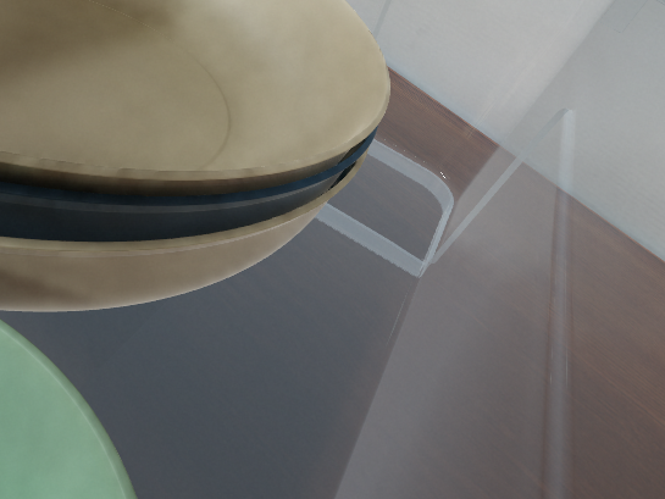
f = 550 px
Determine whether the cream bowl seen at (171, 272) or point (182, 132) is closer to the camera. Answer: The cream bowl seen at (171, 272), it seems.
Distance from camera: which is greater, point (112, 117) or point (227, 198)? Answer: That's point (112, 117).
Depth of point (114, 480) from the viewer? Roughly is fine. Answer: The camera is 7 centimetres from point (114, 480).
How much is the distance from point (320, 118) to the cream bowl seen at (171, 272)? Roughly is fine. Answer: Around 10 centimetres.
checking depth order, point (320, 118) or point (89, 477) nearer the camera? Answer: Point (89, 477) sits closer.
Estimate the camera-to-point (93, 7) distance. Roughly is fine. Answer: It's about 22 centimetres away.
